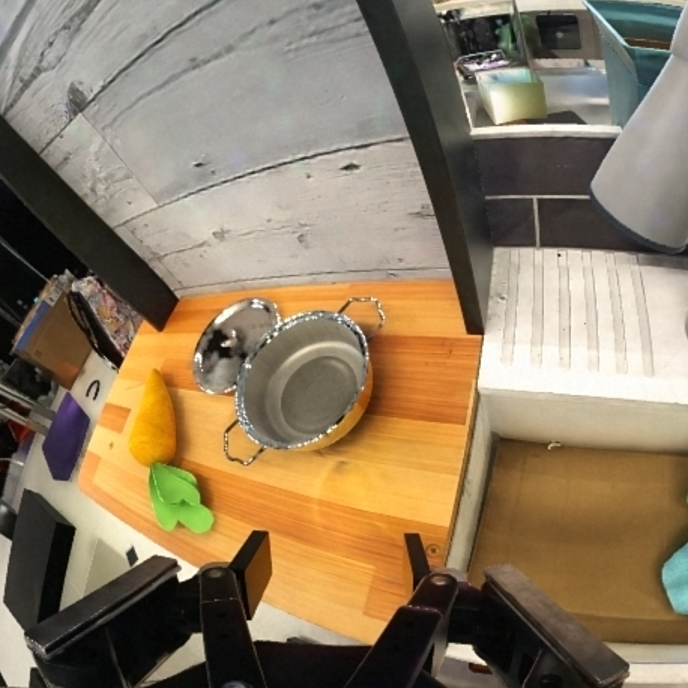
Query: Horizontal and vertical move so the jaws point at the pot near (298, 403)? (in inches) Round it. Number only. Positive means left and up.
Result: [+1, +2]
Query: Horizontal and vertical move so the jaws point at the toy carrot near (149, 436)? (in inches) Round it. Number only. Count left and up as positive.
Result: [+6, +1]
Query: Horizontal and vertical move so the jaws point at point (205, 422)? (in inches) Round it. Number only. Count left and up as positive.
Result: [+5, +1]
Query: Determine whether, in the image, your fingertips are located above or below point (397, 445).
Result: below
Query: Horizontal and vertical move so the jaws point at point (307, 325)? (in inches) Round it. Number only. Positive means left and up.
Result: [+1, +4]
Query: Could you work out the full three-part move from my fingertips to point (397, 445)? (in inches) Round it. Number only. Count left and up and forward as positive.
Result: [-1, +1, +3]
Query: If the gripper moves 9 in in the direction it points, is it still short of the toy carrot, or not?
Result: nope
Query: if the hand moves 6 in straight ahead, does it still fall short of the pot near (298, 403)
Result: nope
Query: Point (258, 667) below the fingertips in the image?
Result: yep
